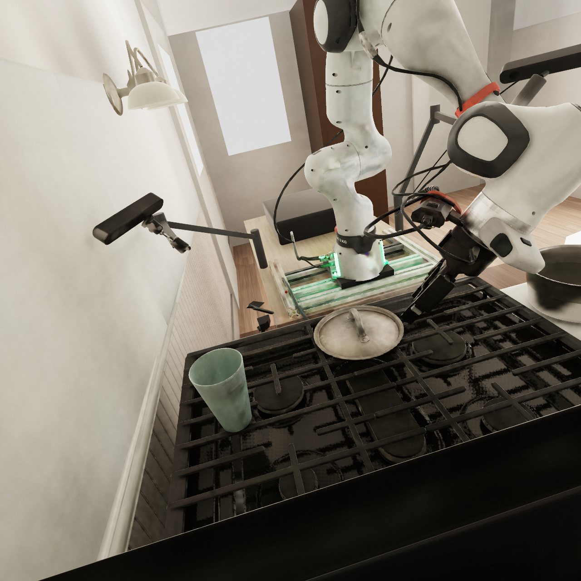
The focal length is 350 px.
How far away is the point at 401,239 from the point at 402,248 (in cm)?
7.1

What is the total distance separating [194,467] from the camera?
0.555 metres

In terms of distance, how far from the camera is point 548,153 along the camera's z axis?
0.418m

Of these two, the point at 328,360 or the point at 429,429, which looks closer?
the point at 429,429

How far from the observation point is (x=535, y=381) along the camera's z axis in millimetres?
629

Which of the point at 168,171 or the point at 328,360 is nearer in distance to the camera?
the point at 328,360

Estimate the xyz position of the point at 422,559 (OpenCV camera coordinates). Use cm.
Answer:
(8.1, 16.5, 21.3)

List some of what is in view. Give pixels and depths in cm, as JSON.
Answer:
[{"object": "light teal cup", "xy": [223, 373], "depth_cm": 61.8}, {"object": "silver lid", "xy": [379, 336], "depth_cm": 73.1}]

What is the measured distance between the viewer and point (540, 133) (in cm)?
42.6

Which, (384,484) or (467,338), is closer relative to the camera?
(384,484)

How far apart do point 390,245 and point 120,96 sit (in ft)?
3.270

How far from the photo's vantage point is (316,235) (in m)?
1.571

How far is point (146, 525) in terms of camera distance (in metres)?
0.604

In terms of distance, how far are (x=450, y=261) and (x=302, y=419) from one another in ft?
1.297

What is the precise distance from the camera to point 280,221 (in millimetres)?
1514

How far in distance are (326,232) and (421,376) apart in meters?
1.036

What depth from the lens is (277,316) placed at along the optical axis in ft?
3.493

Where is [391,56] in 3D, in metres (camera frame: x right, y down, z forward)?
(0.225, -0.519, 0.770)
